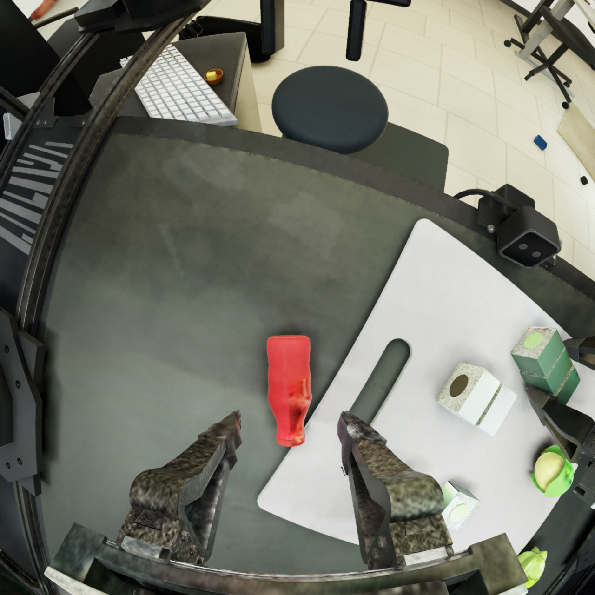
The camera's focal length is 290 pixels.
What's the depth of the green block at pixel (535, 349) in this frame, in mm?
The green block at pixel (535, 349) sits about 177 millimeters away.
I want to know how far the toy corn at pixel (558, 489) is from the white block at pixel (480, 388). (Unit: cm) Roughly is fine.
I'd say 17 centimeters.
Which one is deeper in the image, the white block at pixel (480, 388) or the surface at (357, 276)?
The surface at (357, 276) is farther.
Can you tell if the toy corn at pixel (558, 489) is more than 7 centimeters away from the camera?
Yep
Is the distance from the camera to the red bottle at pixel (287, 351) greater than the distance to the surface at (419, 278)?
Nope
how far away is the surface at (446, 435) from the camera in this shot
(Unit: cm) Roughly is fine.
20 centimeters from the camera.
